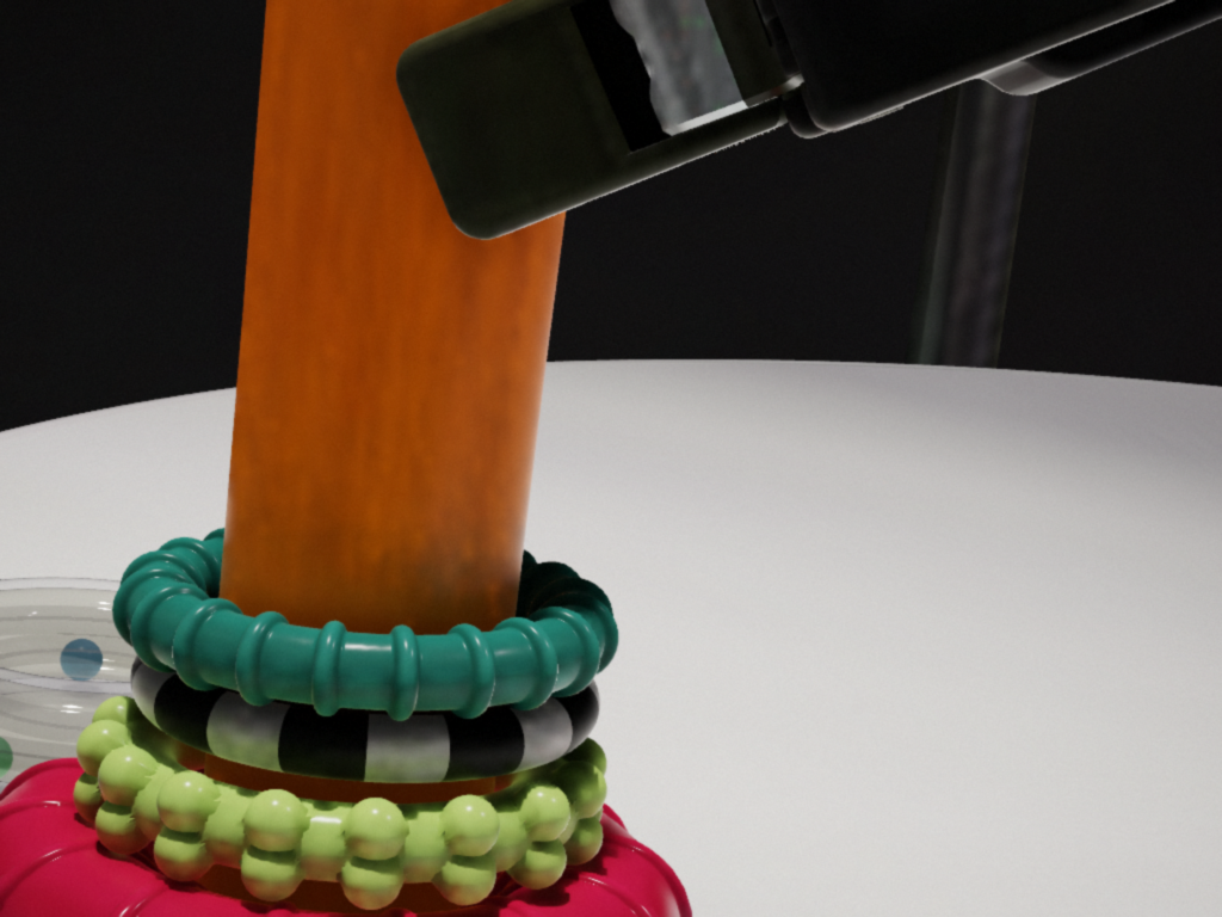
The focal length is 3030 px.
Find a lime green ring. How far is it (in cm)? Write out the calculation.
Position in the image: (130, 763)
Opposite edges: (75, 788), (602, 834)
Size in pixels = sqrt((602 - 75)^2 + (834 - 788)^2) = 529 px
True size ≈ 6.6 cm
Depth = focal length * true size / size in pixels = 3030 * 6.6 / 529 = 37.8 cm
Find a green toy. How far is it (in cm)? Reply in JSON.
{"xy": [531, 644], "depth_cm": 36.5}
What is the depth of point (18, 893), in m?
0.364
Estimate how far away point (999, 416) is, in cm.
95.2
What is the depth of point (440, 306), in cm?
35.8
